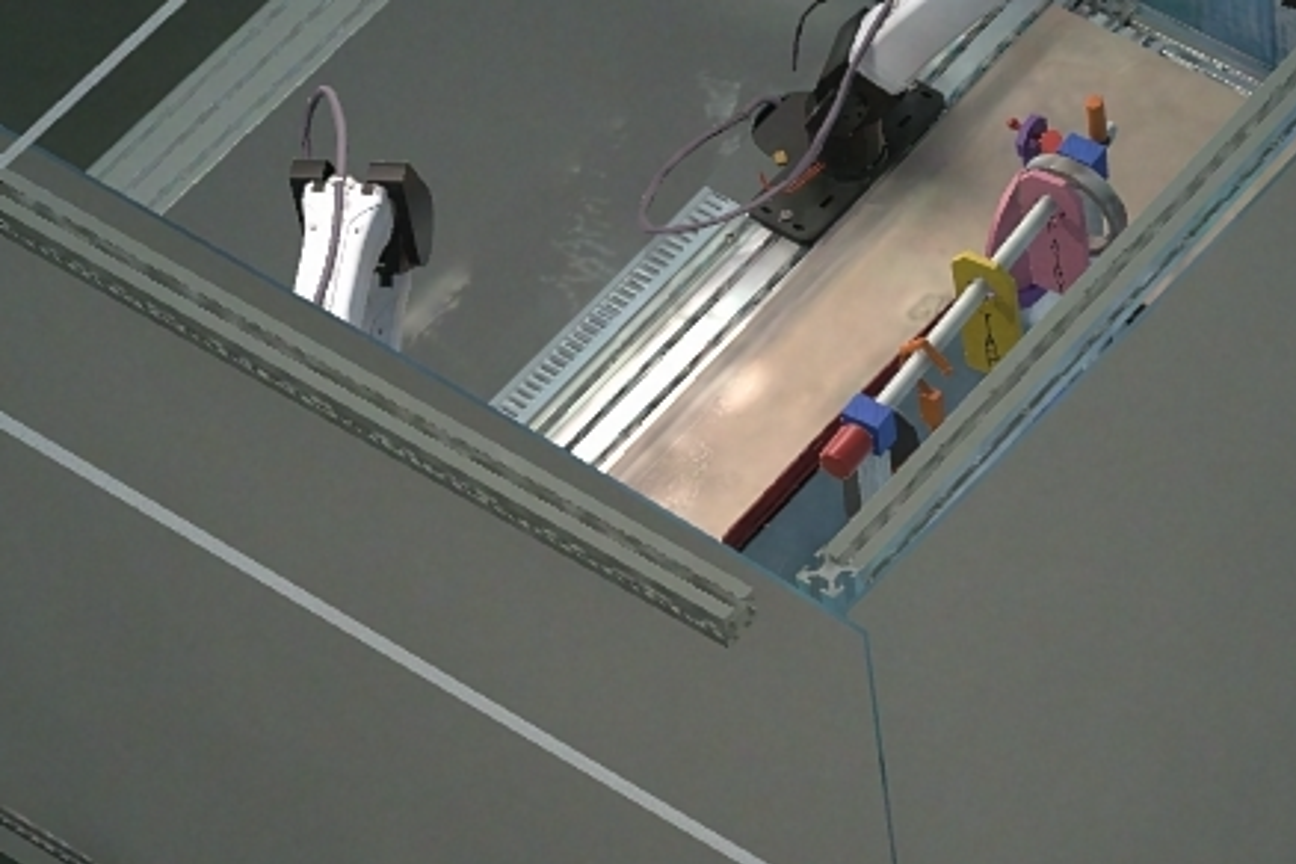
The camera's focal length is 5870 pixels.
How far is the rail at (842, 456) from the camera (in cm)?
442.8
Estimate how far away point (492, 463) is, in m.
3.640
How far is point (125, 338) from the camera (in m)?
3.939
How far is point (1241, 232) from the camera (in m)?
3.709
